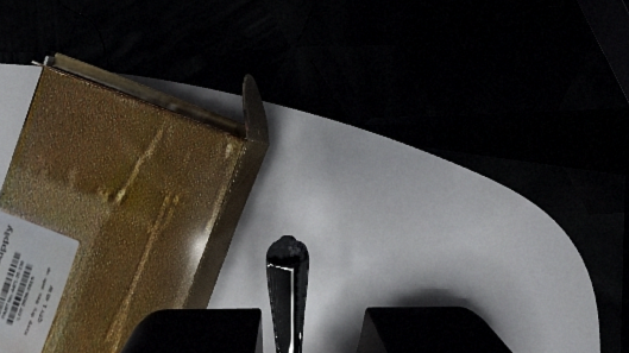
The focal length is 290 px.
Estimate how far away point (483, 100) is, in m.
1.02
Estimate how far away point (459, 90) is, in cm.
101.0
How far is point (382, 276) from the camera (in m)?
0.23
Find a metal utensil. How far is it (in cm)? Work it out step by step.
Pixel: (283, 277)
Opposite edges: (269, 301), (305, 301)
Apparent size = 305 - 269 = 36 px
Physical size ≈ 1.6 cm
Distance = focal length · physical size / apparent size = 290 · 1.6 / 36 = 12.9 cm
